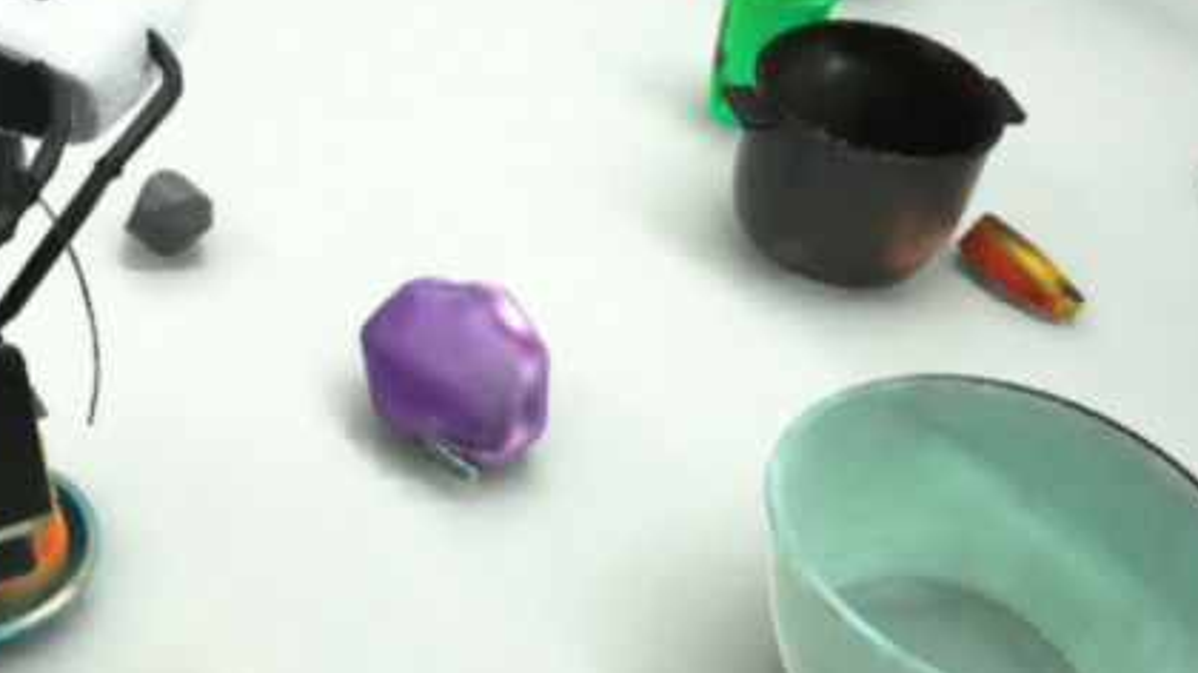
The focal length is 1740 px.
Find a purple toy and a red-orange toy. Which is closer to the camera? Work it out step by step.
Purple toy: at (429, 374), depth ≈ 66.7 cm
Red-orange toy: at (994, 249), depth ≈ 82.1 cm
Depths: 66.7 < 82.1
Answer: purple toy
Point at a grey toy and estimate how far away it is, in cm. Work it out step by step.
Position in the image: (158, 221)
Edges: (145, 247), (193, 183)
Size in pixels = √((193 - 145)² + (247 - 183)²) = 80 px
True size ≈ 3.6 cm
Depth = focal length · true size / size in pixels = 1740 · 3.6 / 80 = 78.3 cm
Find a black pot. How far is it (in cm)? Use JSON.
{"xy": [862, 158], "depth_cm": 75.8}
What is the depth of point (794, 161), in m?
0.78
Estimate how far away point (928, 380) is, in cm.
62.3
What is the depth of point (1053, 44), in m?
1.04
